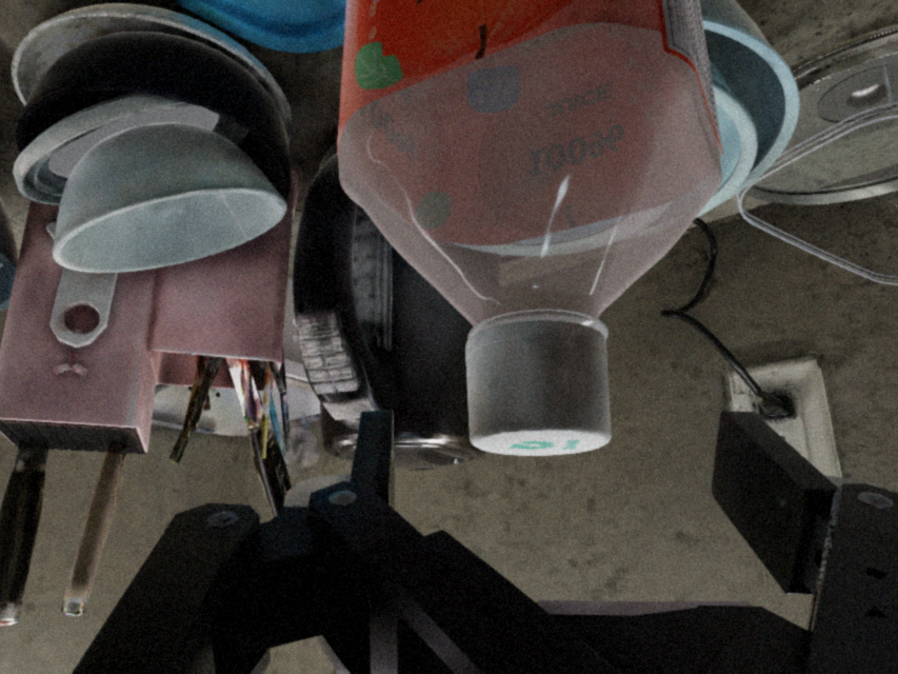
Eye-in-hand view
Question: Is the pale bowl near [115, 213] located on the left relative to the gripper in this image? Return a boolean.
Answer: True

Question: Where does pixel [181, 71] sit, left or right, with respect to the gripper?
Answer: left

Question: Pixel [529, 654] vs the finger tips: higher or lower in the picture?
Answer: Lower

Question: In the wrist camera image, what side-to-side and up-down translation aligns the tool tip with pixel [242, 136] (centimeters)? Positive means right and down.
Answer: (-15.5, -6.3)

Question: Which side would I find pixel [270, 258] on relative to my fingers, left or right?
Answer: left

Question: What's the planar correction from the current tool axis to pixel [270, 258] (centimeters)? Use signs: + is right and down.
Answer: (-15.0, 3.2)

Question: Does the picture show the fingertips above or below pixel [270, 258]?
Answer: Below

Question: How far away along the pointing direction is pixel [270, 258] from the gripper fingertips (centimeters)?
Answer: 40.8

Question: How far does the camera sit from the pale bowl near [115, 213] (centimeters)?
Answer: 39.0

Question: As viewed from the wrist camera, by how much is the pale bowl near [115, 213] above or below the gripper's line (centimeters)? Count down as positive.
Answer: -2.4

